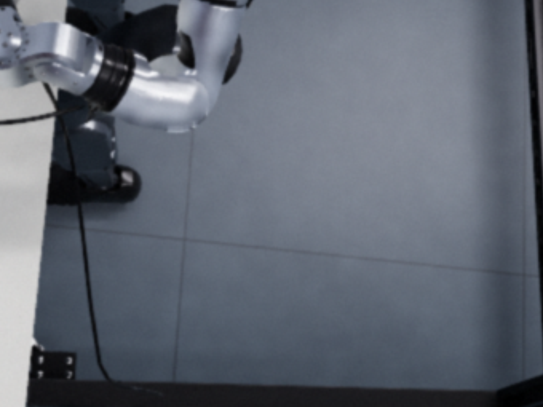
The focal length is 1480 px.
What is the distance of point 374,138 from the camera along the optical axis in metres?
2.591

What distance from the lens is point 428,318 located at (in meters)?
2.533

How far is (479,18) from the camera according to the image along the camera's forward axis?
2.692 meters

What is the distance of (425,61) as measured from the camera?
2648mm

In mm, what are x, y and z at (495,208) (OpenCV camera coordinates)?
(395, 8, 2608)

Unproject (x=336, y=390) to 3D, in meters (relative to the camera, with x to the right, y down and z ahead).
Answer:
(0.101, 0.291, 2.326)

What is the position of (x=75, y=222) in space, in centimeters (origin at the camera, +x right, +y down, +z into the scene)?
(-32.2, 3.1, 244.2)

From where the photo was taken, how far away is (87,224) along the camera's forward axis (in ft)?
8.024

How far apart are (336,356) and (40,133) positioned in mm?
974

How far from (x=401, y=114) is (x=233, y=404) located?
0.638m

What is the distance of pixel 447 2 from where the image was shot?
2.686 m

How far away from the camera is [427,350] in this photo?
2518mm

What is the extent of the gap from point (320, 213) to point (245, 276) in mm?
175

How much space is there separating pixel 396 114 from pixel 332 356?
449 millimetres

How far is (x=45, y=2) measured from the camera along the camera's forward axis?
1680 mm

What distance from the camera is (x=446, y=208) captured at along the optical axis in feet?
8.492

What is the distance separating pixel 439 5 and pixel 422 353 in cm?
63.8

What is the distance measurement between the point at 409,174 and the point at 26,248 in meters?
1.108
